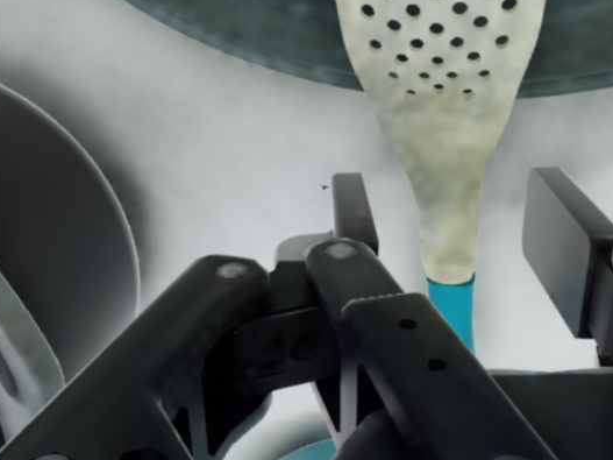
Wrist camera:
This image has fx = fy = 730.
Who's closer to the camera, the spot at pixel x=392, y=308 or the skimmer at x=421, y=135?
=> spot at pixel x=392, y=308
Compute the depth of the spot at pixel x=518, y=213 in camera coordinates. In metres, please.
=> 0.188
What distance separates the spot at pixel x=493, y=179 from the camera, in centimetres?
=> 18.5
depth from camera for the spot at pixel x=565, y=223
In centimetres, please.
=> 14.4
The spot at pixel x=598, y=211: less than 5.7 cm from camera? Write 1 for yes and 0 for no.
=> 0
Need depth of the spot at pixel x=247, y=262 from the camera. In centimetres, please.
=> 12.1
